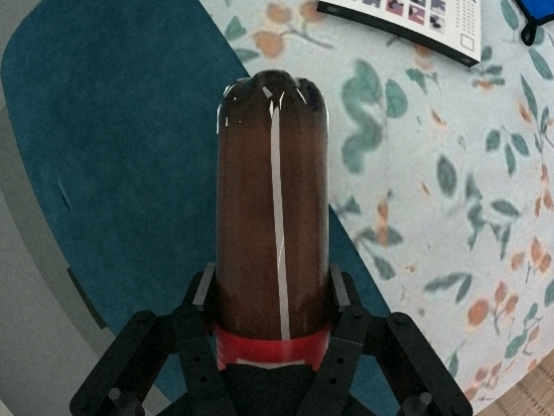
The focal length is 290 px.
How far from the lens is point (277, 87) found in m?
0.121

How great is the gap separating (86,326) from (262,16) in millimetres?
1351

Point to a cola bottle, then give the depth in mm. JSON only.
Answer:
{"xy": [279, 189], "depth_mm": 119}

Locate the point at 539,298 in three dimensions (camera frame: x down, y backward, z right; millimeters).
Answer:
(105, -220, 301)

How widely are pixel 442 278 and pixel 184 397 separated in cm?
22.2

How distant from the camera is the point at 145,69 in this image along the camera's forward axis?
0.199 m

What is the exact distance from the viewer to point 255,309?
117mm

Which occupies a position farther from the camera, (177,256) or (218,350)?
(177,256)

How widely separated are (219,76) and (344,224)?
147mm

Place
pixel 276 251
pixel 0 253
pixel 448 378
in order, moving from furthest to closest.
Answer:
pixel 0 253
pixel 276 251
pixel 448 378

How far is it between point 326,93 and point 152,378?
0.676ft

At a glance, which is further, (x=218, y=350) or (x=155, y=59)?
(x=155, y=59)

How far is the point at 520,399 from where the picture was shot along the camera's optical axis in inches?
13.15

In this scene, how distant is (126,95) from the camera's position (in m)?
0.202

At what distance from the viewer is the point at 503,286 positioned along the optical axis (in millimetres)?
217

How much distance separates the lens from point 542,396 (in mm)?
297

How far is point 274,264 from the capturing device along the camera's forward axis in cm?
11.7

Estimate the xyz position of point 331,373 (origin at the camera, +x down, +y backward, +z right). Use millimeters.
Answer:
(54, -81, 17)
